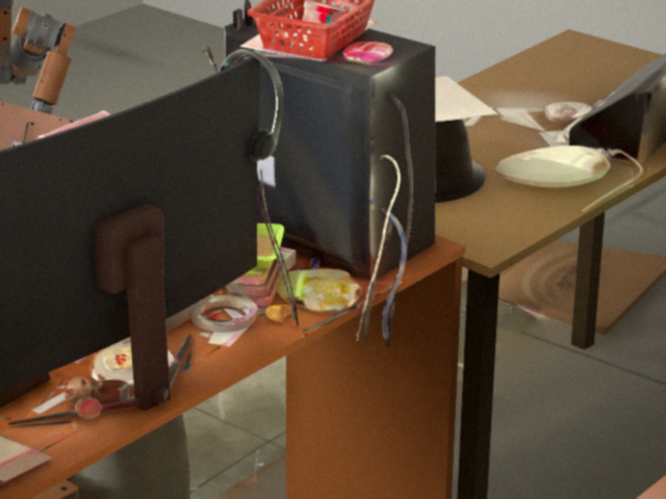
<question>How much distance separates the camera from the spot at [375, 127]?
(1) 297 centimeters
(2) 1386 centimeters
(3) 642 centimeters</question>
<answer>(1)</answer>
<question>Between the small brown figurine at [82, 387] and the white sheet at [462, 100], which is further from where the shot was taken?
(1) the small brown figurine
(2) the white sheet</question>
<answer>(2)</answer>
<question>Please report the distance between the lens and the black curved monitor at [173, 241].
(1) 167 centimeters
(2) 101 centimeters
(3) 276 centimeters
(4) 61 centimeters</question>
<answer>(3)</answer>
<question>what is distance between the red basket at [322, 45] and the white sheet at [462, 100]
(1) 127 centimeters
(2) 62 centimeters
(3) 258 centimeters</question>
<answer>(2)</answer>
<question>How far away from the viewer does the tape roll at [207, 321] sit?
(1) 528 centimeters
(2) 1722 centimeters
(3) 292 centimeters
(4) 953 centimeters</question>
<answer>(3)</answer>
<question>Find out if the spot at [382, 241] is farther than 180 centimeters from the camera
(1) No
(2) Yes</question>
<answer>(2)</answer>
